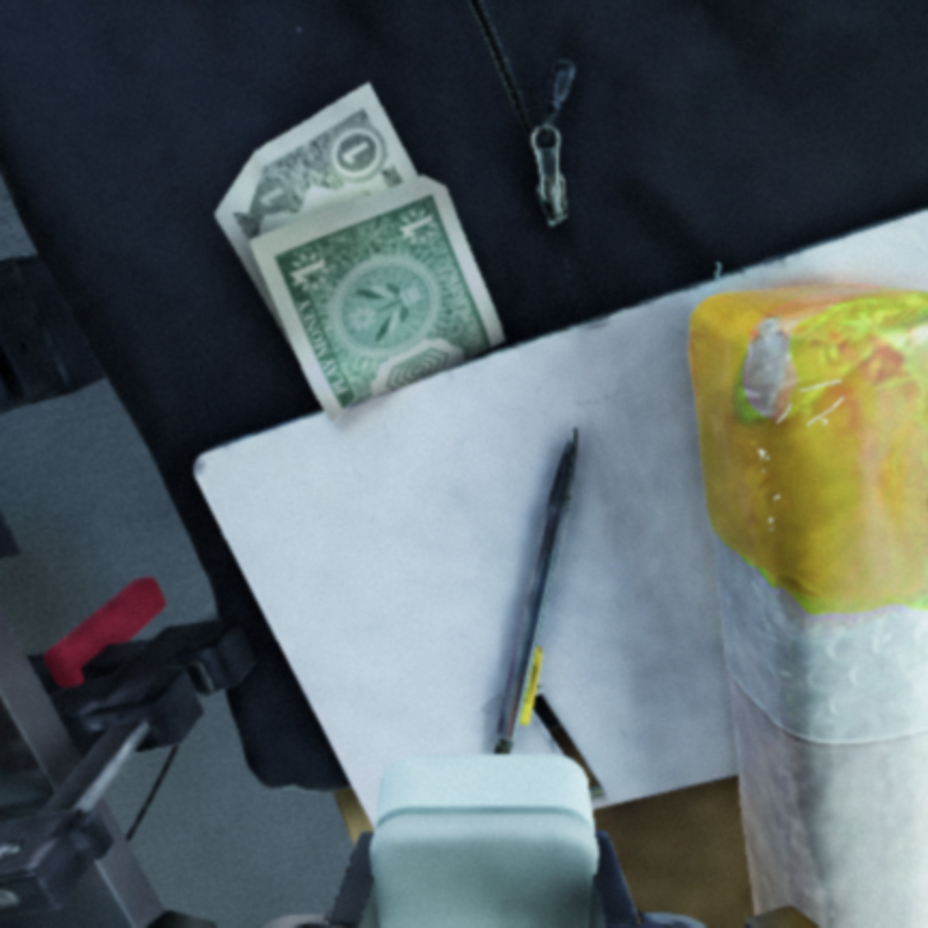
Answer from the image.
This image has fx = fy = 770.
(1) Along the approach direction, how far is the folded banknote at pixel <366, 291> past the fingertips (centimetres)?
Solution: 8.2 centimetres
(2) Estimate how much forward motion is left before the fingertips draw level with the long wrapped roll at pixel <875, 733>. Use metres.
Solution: 0.062 metres
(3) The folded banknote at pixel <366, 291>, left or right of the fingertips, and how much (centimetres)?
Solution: 3.9 centimetres left
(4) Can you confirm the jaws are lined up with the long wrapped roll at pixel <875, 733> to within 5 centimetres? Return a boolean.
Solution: False
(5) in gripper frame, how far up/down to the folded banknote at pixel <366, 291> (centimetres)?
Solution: 14.7 centimetres up
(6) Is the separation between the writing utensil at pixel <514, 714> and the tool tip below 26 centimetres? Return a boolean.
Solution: True
